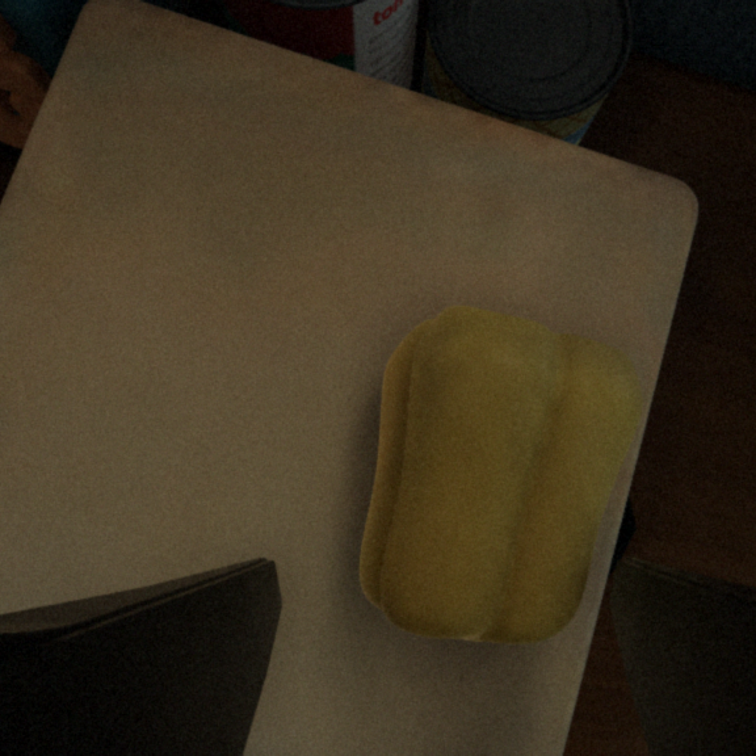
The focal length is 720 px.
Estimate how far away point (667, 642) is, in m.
0.096
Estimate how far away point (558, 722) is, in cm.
14.9
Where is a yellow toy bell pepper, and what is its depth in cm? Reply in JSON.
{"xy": [511, 412], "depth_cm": 11.3}
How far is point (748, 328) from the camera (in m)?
0.273
